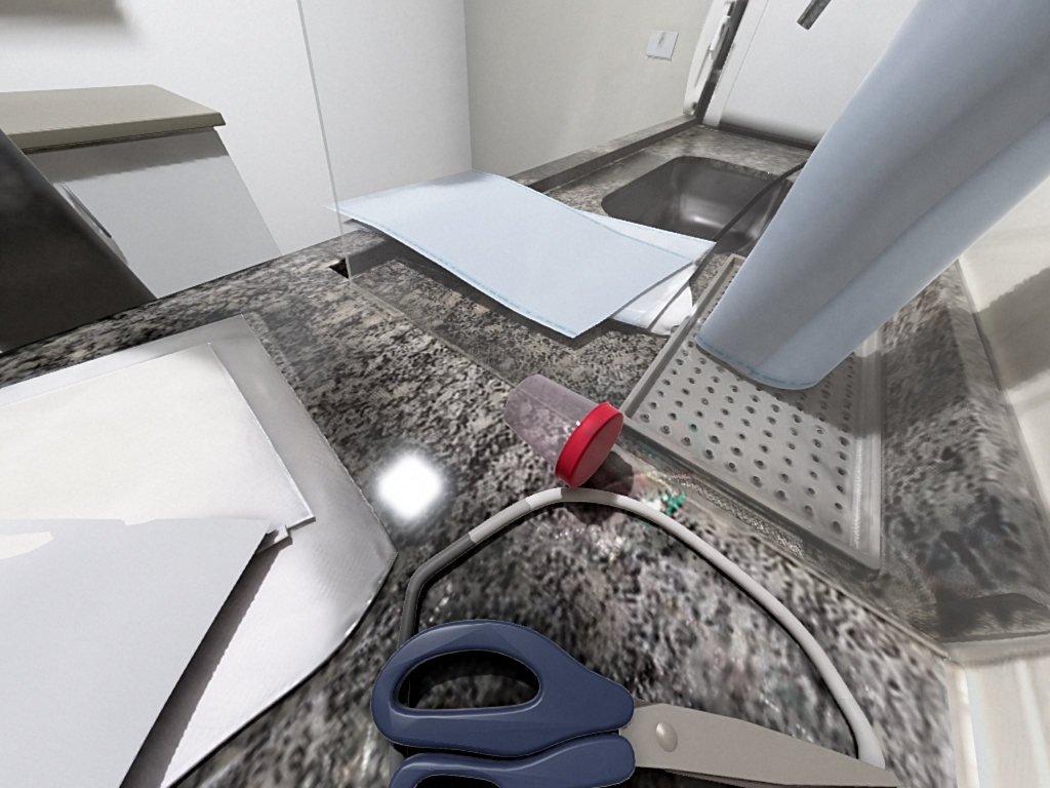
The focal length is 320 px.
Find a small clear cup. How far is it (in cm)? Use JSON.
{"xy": [540, 406], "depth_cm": 18.6}
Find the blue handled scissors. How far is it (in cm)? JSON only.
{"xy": [667, 738], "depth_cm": 12.0}
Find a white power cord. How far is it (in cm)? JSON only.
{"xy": [864, 745], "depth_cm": 12.9}
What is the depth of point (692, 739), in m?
0.12
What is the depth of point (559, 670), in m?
0.13
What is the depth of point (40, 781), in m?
0.10
